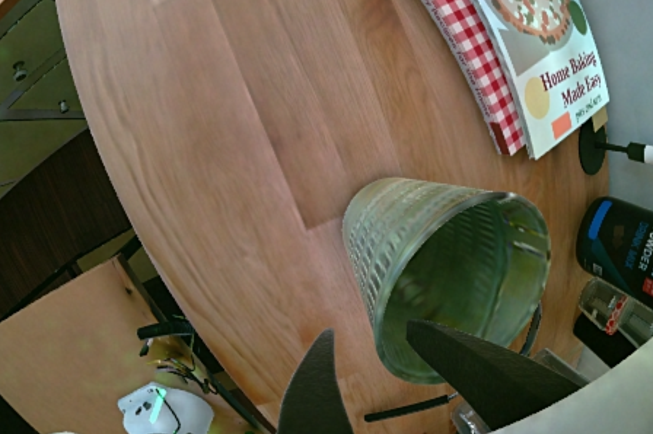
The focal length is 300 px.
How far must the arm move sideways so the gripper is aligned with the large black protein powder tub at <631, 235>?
15.6 in right
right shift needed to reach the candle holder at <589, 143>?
yes
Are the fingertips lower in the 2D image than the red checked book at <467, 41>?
yes
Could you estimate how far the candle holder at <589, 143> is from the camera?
11.0 in
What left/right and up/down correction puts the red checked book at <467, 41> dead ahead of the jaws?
4.6 in right, then 8.7 in up
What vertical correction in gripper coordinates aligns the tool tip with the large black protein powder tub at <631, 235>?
1.3 in up
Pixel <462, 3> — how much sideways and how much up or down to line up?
4.6 in right, then 10.2 in up
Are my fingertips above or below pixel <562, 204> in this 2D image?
below
